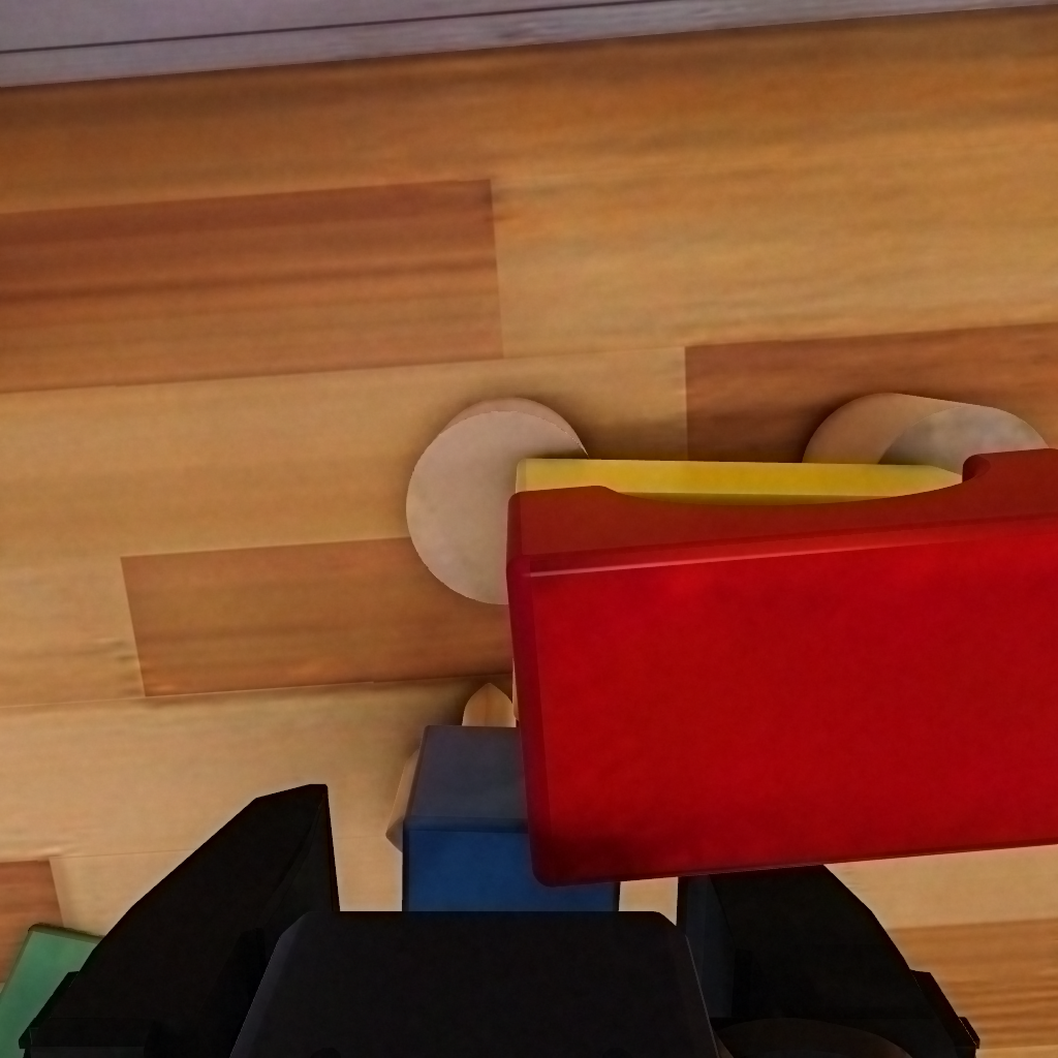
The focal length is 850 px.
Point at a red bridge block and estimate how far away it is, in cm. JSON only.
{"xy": [815, 708], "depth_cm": 6.8}
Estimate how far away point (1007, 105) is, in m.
0.140
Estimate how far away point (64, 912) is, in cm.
17.2
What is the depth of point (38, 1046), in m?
0.077
